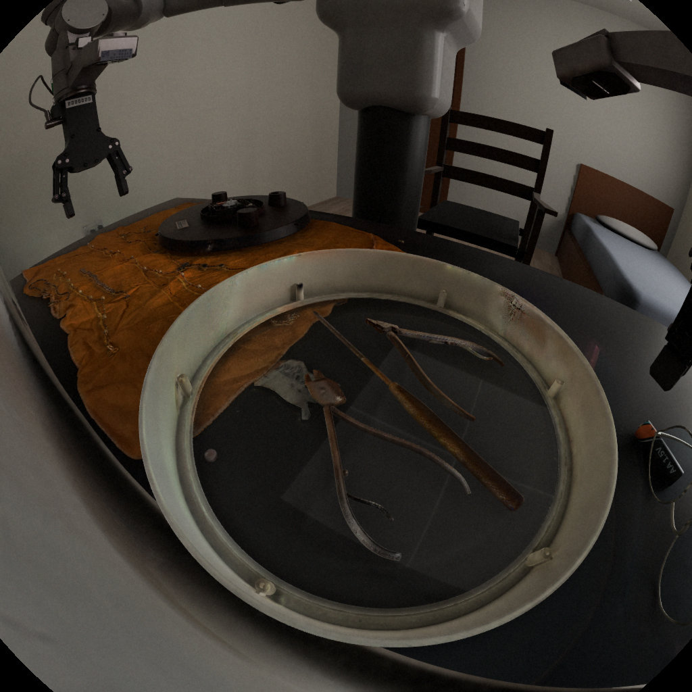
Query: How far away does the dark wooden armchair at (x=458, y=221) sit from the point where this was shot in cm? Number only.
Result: 130.7
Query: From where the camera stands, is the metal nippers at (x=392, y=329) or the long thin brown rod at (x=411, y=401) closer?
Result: long thin brown rod
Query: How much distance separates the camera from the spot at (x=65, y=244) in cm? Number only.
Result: 108.0
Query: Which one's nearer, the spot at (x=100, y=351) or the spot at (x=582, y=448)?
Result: spot at (x=582, y=448)
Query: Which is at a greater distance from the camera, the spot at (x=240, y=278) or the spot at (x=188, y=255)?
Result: spot at (x=188, y=255)
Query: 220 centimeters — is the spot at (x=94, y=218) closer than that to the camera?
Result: yes
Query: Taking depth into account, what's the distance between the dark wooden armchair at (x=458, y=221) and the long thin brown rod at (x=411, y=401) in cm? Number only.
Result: 139.8
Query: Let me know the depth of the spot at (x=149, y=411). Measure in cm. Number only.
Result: 10.4
